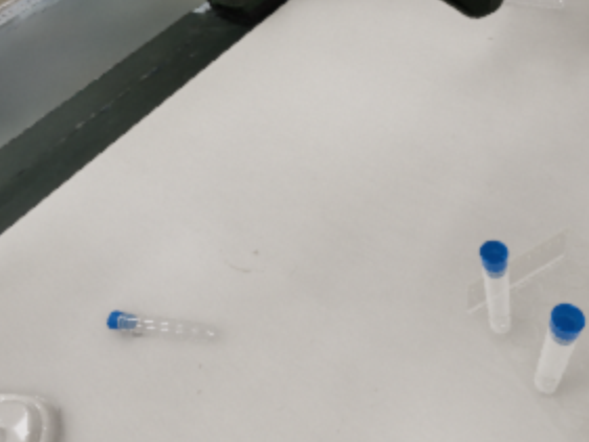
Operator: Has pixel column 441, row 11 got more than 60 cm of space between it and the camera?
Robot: no
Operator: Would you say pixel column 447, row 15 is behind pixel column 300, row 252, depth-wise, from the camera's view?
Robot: yes
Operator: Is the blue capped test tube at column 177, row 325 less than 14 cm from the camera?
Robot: no
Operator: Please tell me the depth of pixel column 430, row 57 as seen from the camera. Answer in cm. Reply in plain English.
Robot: The depth is 43.8 cm.
